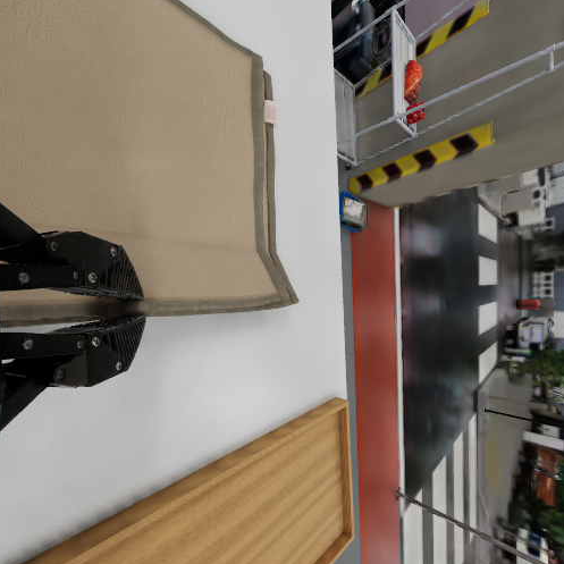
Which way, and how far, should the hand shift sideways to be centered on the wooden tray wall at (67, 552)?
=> left 7 centimetres
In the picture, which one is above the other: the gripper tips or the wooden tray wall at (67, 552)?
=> the gripper tips
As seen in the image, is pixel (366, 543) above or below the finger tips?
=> below
